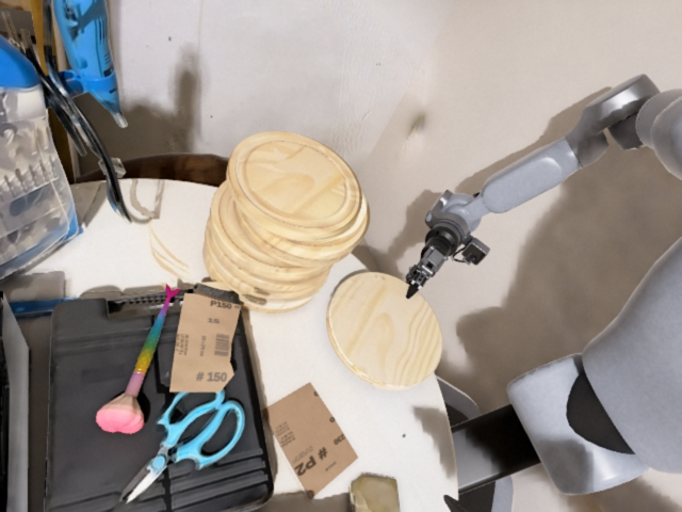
1. Is the separation between the light blue scissors at [150, 474] and the camera under 900 millimetres? (Y/N)
Y
2. Report the depth value at the pale round wooden board at [382, 324].
687 millimetres from the camera.
3. Does the camera see the spot at pixel [223, 252] at a greater distance than the spot at pixel [679, 356]? (Y/N)
Y
4. I need the actual distance from the small brown sandpaper sheet at [304, 433] to the pale round wooden board at [382, 324], not the on-screen one.
Looks like 204 millimetres.
